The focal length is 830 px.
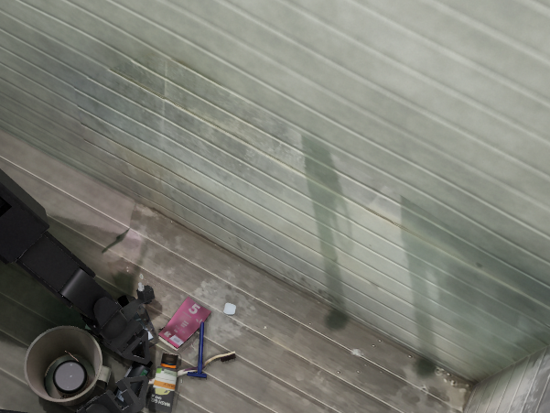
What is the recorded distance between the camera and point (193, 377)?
170.9cm

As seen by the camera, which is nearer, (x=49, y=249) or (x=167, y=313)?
(x=49, y=249)

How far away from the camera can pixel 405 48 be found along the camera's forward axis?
39.19 inches

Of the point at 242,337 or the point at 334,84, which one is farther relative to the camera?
the point at 242,337

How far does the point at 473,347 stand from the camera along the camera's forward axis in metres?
1.624

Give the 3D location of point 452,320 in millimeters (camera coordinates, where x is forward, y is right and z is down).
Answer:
(1561, 333, 213)

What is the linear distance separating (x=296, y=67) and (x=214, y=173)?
0.440 meters

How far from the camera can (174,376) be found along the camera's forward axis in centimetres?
167.1

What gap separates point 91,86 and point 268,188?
0.361 m

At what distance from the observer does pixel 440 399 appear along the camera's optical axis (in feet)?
5.767

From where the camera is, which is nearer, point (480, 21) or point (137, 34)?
point (480, 21)

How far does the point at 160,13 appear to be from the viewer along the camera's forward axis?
1.192 metres

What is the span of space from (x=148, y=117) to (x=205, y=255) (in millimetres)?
437

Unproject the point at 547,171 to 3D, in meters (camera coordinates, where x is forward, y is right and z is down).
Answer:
(1.062, 0.348, -0.044)

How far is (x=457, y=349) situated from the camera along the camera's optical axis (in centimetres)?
166.7

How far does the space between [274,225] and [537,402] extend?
0.566m

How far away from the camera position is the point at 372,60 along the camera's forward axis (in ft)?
3.425
